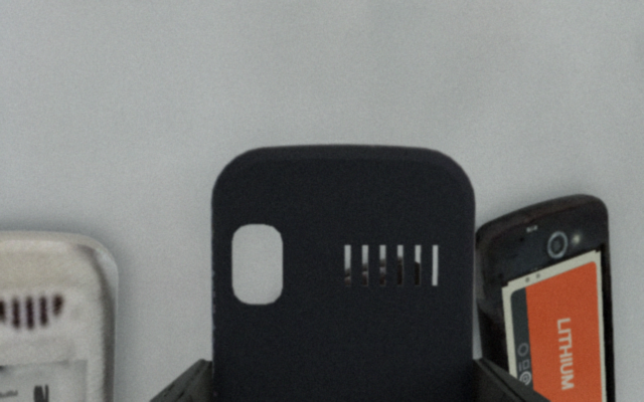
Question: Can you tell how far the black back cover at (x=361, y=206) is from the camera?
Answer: 10.3 cm

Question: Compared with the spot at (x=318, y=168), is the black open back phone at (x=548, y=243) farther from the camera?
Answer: Yes

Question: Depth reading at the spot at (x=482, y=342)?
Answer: 22.4 cm

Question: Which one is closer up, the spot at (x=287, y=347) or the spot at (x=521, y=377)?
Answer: The spot at (x=287, y=347)

